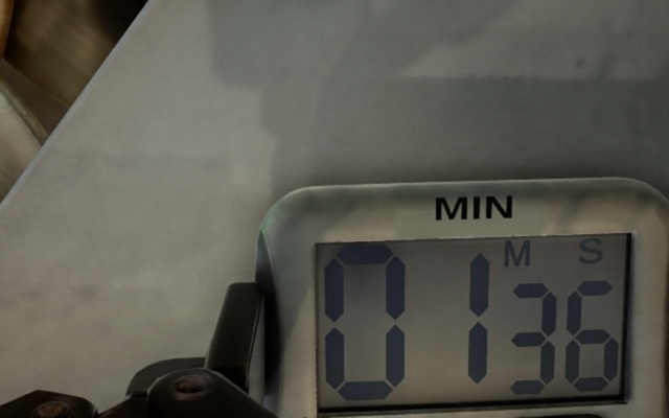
Let me know the depth of the point at <402, 188>.
Answer:
about 15.2 centimetres
Checking: how far is the point at <485, 294> from the point at <463, 315>?
Answer:
about 0.6 centimetres
Give me the depth of the point at <485, 294>.
Answer:
about 15.4 centimetres
